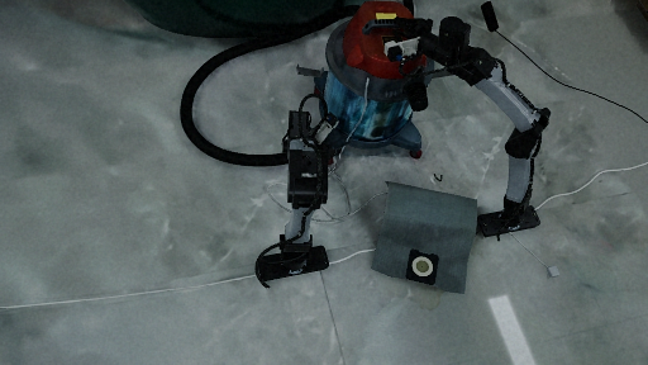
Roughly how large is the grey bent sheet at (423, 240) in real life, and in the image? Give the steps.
True size ≈ 27.8 cm
Edge pixels: (416, 281), (433, 190)
Apparent size = √((433 − 416)² + (281 − 190)²) = 93 px
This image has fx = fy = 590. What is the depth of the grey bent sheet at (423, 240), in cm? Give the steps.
Distance from the camera = focal length × true size ÷ apparent size = 590 × 27.8 ÷ 93 = 176.4 cm
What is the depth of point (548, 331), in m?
1.715
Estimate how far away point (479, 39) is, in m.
2.272
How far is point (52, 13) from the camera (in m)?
2.054
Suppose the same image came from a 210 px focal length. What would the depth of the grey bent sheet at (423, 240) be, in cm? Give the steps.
Distance from the camera = focal length × true size ÷ apparent size = 210 × 27.8 ÷ 93 = 62.8 cm
